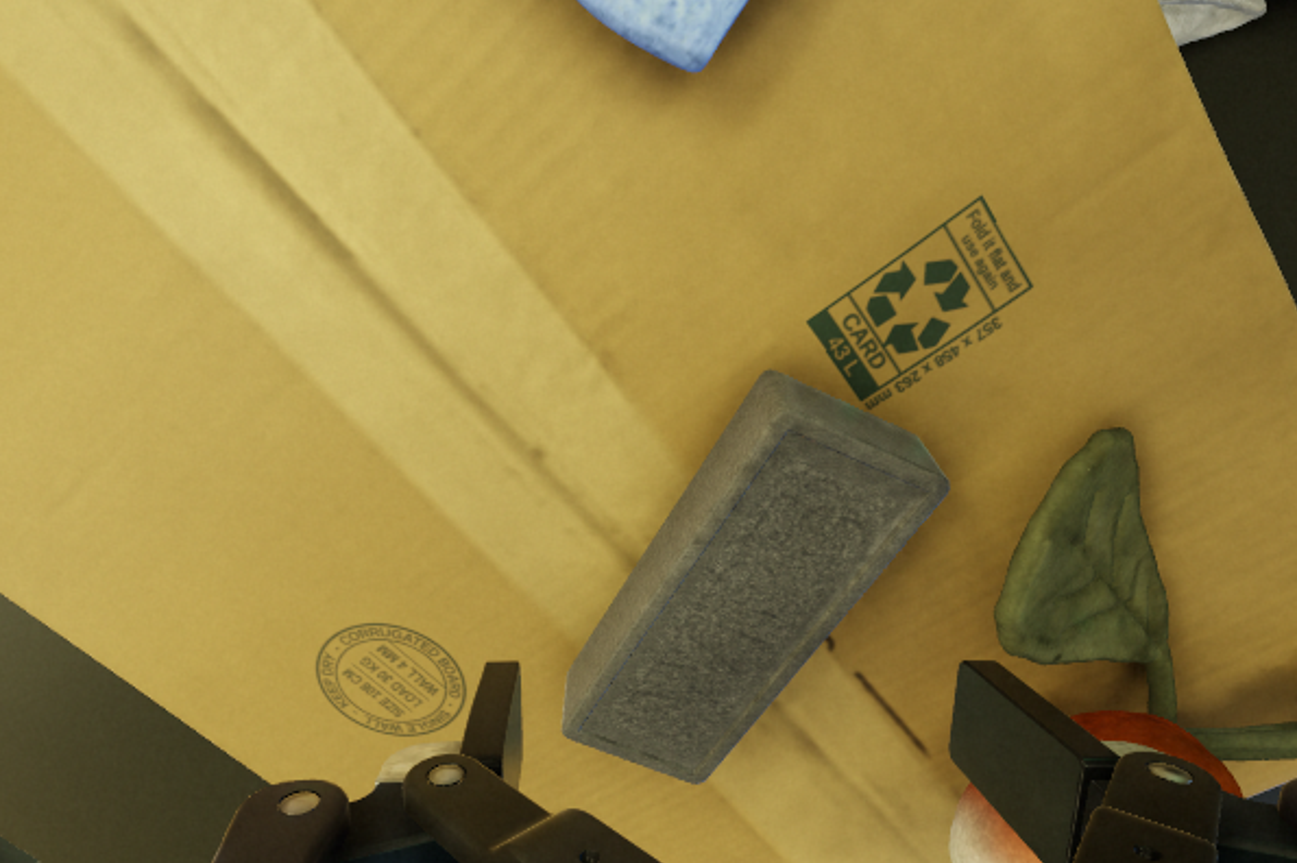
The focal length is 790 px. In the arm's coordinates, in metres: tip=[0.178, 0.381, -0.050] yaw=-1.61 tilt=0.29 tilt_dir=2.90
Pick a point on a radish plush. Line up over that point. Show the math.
Radish plush: pixel (1077, 582)
Where the gripper would land: (705, 550)
Offset right in the picture ~ 0.105 m
Offset up in the picture ~ -0.012 m
Picture right, in the arm's axes = (cos(yaw), sin(yaw)) = (cos(-1.61), sin(-1.61)) = (-0.039, -0.999)
Picture up, in the arm's axes = (-sin(yaw), cos(yaw)) = (0.999, -0.039)
Move = offset right * picture right + offset up * picture up = 0.105 * (-0.039, -0.999) + (-0.012) * (0.999, -0.039) = (-0.016, -0.104) m
Goal = tip + move = (0.178, 0.381) + (-0.016, -0.104) = (0.162, 0.277) m
Distance to move = sqrt((-0.016)**2 + (-0.104)**2) = 0.105 m
Lined up to begin with (within 0.02 m)? 0.105 >= 0.02, so no
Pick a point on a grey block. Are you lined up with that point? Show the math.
Grey block: pixel (746, 604)
Where the gripper would land: (705, 550)
Offset right in the picture ~ 0.013 m
Offset up in the picture ~ -0.018 m
Picture right, in the arm's axes = (cos(yaw), sin(yaw)) = (cos(-1.61), sin(-1.61)) = (-0.039, -0.999)
Picture up, in the arm's axes = (-sin(yaw), cos(yaw)) = (0.999, -0.039)
Move = offset right * picture right + offset up * picture up = 0.013 * (-0.039, -0.999) + (-0.018) * (0.999, -0.039) = (-0.018, -0.012) m
Goal = tip + move = (0.178, 0.381) + (-0.018, -0.012) = (0.160, 0.369) m
Distance to move = sqrt((-0.018)**2 + (-0.012)**2) = 0.022 m
Lined up (within 0.02 m)? 0.022 >= 0.02, so no
